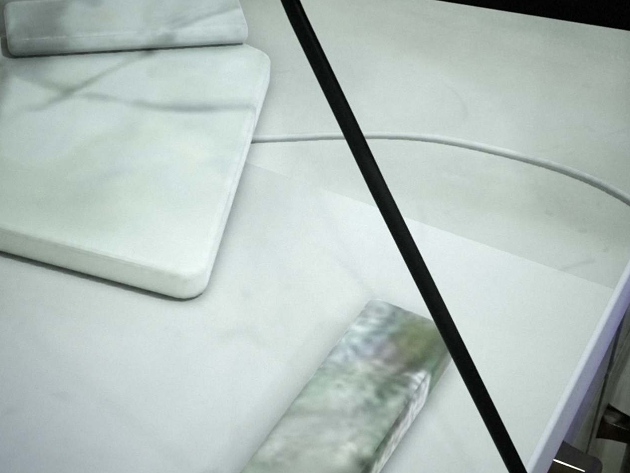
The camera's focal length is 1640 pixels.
Which of the spot at pixel 569,446 or the spot at pixel 523,343 is the shorter distance from the camera? Answer in JSON.
Answer:
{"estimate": "spot at pixel 523,343"}
What depth does the camera see the spot at pixel 533,387 at (centimetres)? Answer in JSON.
Answer:
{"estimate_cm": 65.5}
Say the depth of the spot at pixel 271,130. (Unit: centimetres) Answer in JSON.
Answer:
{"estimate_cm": 77.5}
